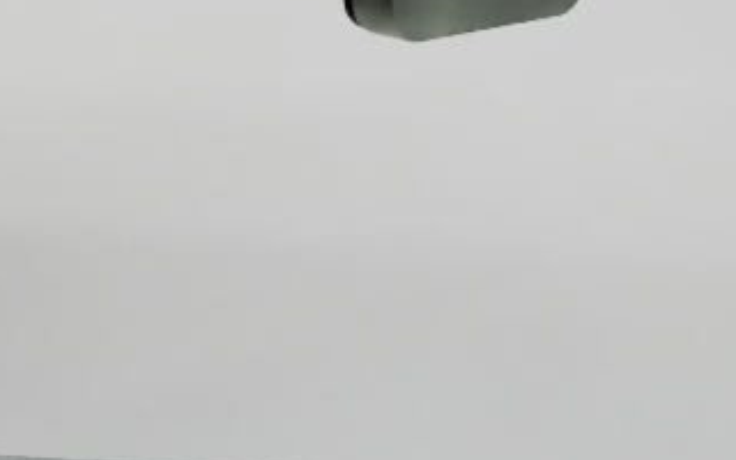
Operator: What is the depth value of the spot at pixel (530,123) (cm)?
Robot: Looks like 54.4 cm.
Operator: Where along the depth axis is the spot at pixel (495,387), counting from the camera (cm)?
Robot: Maybe 43.6 cm.
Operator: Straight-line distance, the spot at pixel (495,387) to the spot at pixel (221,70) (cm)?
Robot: My estimate is 14.7 cm.
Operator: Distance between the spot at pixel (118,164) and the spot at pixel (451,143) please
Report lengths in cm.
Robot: Roughly 4.8 cm.
